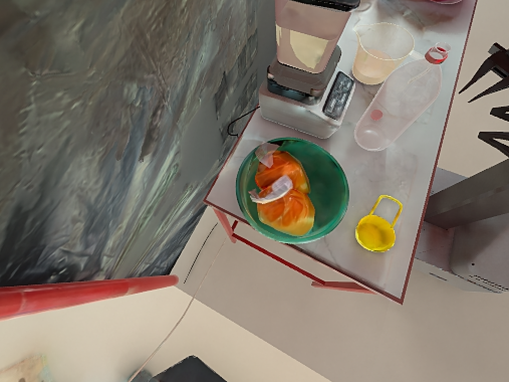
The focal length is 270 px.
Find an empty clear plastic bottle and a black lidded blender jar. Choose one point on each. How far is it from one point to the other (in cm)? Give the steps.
Empty clear plastic bottle: at (416, 84), depth ≈ 53.0 cm
Black lidded blender jar: at (300, 30), depth ≈ 54.1 cm
Difference across the image ≈ 24.7 cm
Depth difference = 54.1 − 53.0 = 1.1 cm
Straight-line distance = √(difference across the image² + depth difference²) = √(24.7² + 1.1²) = 24.7 cm
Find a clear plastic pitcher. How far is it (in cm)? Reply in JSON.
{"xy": [374, 64], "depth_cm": 77.1}
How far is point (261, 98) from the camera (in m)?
0.744
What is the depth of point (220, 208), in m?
0.752
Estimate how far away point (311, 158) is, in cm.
72.7
